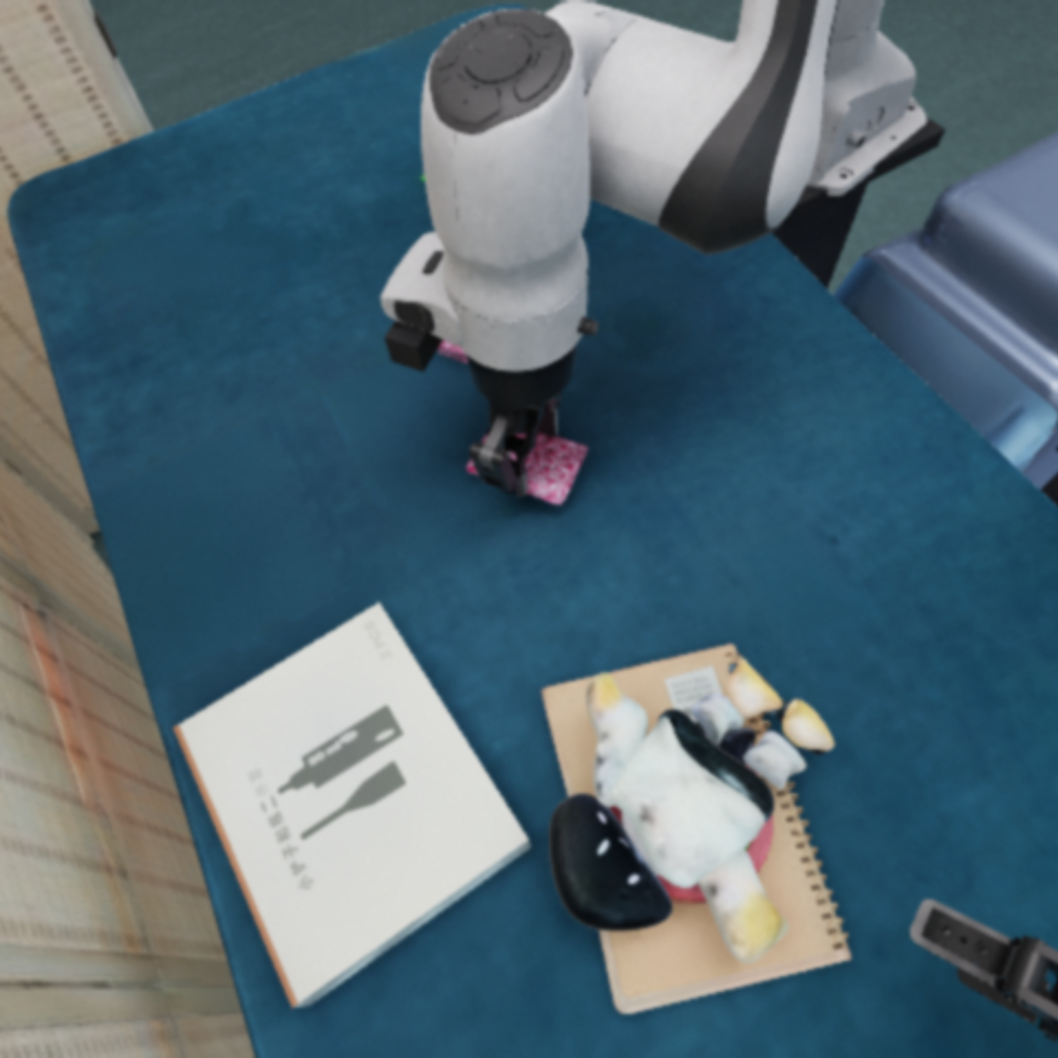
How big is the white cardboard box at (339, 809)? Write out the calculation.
Actual size ≈ 20.5 cm
Edges: (256, 677), (414, 929)
Size in pixels = sqrt((414 - 256)^2 + (929 - 677)^2) = 297 px
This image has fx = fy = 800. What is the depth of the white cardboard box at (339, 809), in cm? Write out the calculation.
Distance = focal length * actual size / size in pixels = 800 * 20.5 / 297 = 55.2 cm
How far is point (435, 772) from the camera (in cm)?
54.0
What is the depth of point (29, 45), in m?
0.878
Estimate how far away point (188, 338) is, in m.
0.808
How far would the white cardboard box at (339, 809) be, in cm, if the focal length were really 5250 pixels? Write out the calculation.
Distance = focal length * actual size / size in pixels = 5250 * 20.5 / 297 = 362.4 cm
